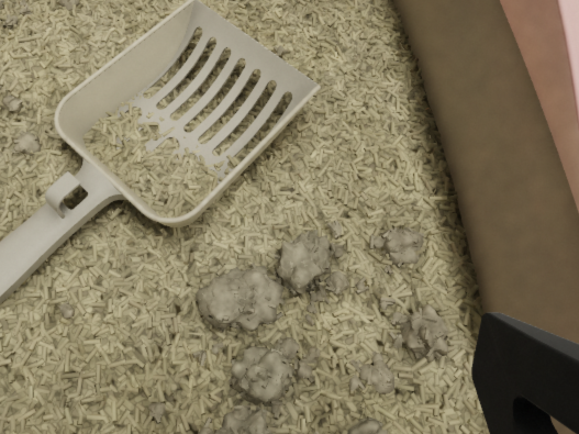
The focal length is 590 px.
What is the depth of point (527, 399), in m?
0.088
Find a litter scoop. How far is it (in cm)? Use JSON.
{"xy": [37, 233], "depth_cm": 27.9}
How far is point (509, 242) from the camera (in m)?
0.256
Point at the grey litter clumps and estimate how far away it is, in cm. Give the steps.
Pixel: (220, 302)
Edges: (203, 316), (279, 284)
Size in the image = √((279 - 203)² + (316 - 284)²) = 82 px
True size ≈ 3.9 cm
Depth = focal length × true size / size in the image = 590 × 3.9 / 82 = 28.1 cm
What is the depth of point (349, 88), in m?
0.349
